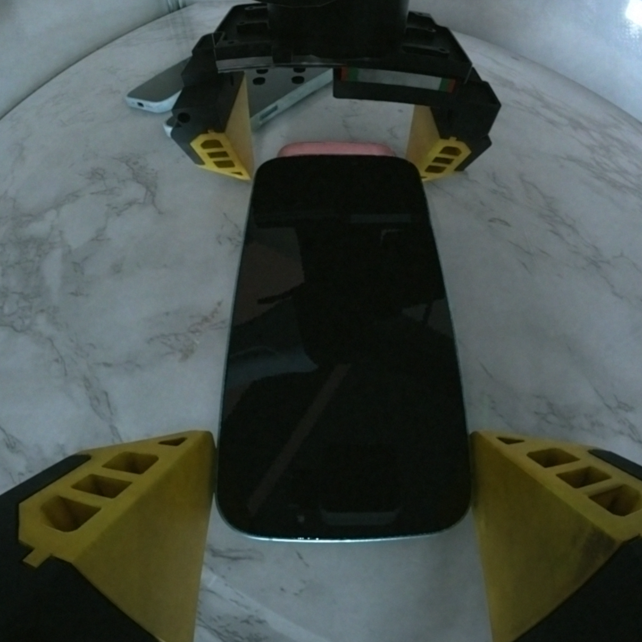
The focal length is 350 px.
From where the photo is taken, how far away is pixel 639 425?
128mm

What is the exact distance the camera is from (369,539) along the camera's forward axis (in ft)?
0.26

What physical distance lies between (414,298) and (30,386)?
200mm

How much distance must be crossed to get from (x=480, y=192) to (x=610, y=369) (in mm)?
134

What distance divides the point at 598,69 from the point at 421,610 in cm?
59.8

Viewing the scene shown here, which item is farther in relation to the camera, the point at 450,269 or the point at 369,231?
the point at 450,269

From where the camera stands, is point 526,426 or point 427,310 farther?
point 526,426

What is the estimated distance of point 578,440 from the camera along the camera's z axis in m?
0.13

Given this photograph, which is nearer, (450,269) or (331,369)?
(331,369)

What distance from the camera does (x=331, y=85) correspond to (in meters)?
0.26

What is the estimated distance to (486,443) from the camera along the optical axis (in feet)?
0.26

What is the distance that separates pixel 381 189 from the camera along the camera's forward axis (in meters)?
0.13

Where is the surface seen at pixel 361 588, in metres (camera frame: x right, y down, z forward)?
(0.015, 0.105, 0.109)

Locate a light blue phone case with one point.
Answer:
(307, 89)

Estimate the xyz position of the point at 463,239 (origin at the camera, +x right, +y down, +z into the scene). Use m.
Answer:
(0.079, -0.045, 0.180)

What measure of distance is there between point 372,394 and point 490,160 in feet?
0.69

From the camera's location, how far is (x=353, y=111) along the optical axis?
0.24 m

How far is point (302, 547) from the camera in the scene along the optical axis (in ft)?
0.38
